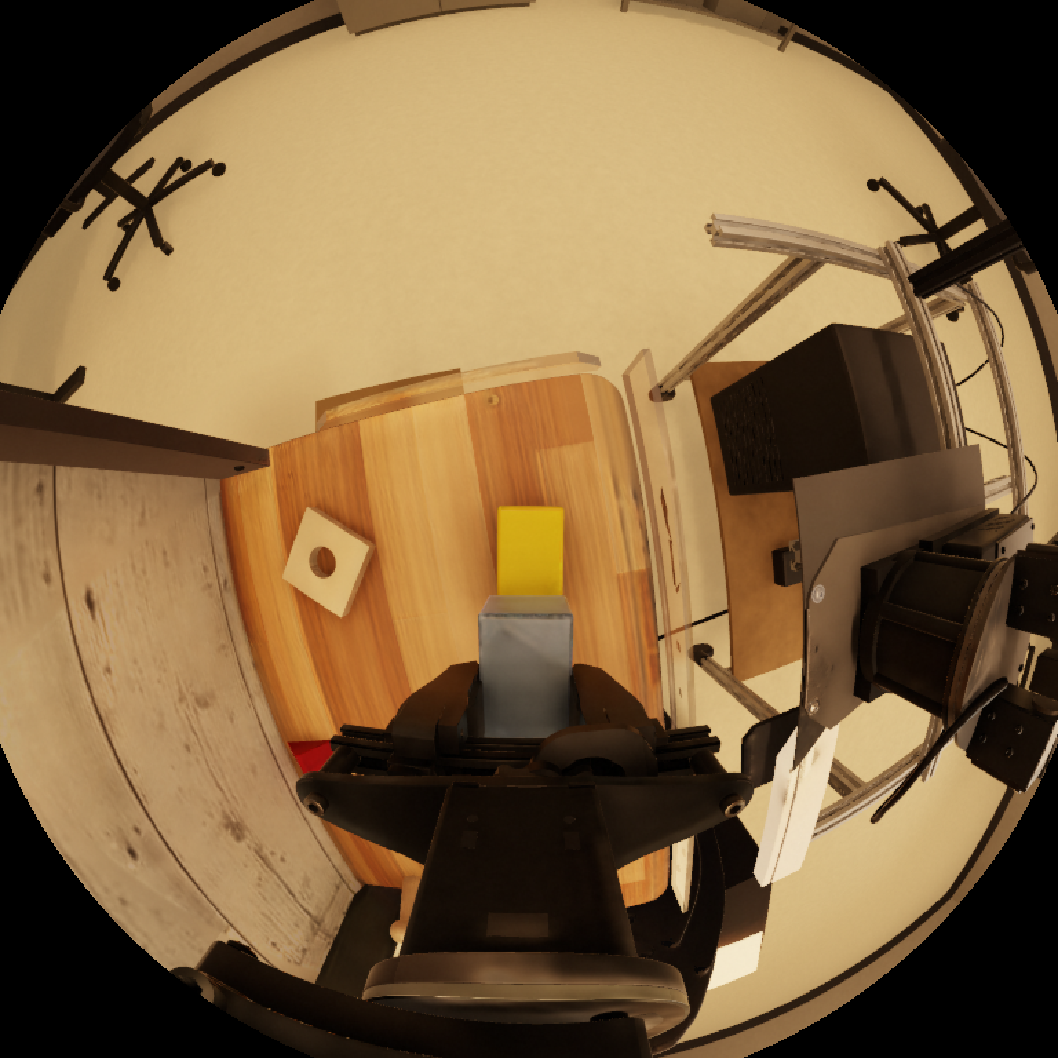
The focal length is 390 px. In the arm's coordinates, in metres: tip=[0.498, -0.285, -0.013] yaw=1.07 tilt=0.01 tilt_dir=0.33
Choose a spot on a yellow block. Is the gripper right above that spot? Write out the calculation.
Yellow block: pixel (520, 571)
Spot straight below the gripper: (526, 631)
Offset right in the picture ~ -0.003 m
Offset up in the picture ~ 0.036 m
Picture right, in the arm's axes = (cos(yaw), sin(yaw)) = (cos(1.07), sin(1.07)) = (0.480, 0.877)
Picture up, in the arm's axes = (-sin(yaw), cos(yaw)) = (-0.877, 0.480)
Move = offset right * picture right + offset up * picture up = -0.003 * (0.480, 0.877) + 0.036 * (-0.877, 0.480) = (-0.033, 0.015) m
New position = tip + move = (0.498, -0.285) + (-0.033, 0.015) = (0.465, -0.270) m
Length of the move = sqrt((-0.033)**2 + 0.015**2) = 0.036 m
Lined up (within 0.02 m)? 0.036 >= 0.02, so no
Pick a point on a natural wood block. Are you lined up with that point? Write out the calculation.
Natural wood block: pixel (305, 565)
Spot straight below the gripper: (526, 631)
Offset right in the picture ~ -0.119 m
Offset up in the picture ~ 0.034 m
Picture right, in the arm's axes = (cos(yaw), sin(yaw)) = (cos(1.07), sin(1.07)) = (0.480, 0.877)
Picture up, in the arm's axes = (-sin(yaw), cos(yaw)) = (-0.877, 0.480)
Move = offset right * picture right + offset up * picture up = -0.119 * (0.480, 0.877) + 0.034 * (-0.877, 0.480) = (-0.087, -0.088) m
New position = tip + move = (0.498, -0.285) + (-0.087, -0.088) = (0.411, -0.373) m
Length of the move = sqrt((-0.087)**2 + (-0.088)**2) = 0.124 m
Lined up (within 0.02 m)? 0.124 >= 0.02, so no
